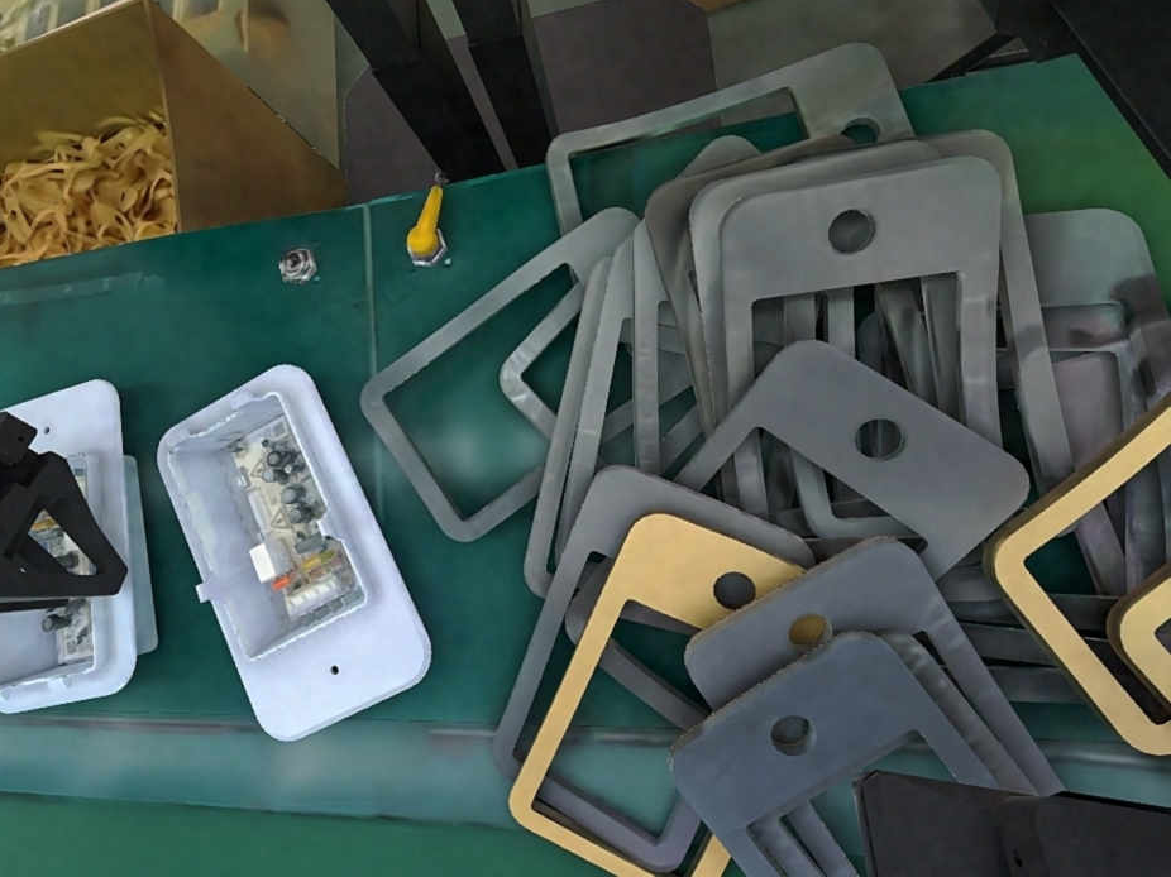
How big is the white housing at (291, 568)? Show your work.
Actual size ≈ 17.6 cm
Endpoints: (216, 401), (356, 711)
Apparent size = √((356 − 216)² + (711 − 401)²) = 340 px
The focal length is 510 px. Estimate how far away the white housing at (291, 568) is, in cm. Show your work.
Depth = focal length × actual size / apparent size = 510 × 17.6 / 340 = 26.4 cm
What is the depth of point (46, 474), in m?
0.234
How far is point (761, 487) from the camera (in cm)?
22.0
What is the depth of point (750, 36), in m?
1.010
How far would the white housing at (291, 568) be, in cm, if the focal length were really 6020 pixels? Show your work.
Depth = focal length × actual size / apparent size = 6020 × 17.6 / 340 = 311.6 cm
